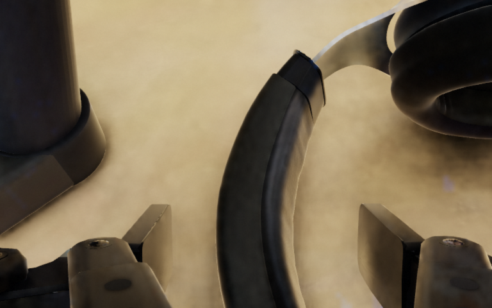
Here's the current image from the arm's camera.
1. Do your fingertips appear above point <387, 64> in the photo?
no
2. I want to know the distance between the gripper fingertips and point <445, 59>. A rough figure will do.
0.09 meters
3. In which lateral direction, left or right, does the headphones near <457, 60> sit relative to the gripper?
right
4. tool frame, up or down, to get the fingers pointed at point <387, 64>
up
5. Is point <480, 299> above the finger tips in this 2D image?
no
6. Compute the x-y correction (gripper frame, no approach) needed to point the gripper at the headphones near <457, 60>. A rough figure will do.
0.07 meters right, then 0.06 meters up
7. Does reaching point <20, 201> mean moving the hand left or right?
left
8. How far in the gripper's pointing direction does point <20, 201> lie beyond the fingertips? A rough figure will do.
0.04 meters
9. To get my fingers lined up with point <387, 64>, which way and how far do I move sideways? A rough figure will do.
0.06 meters right
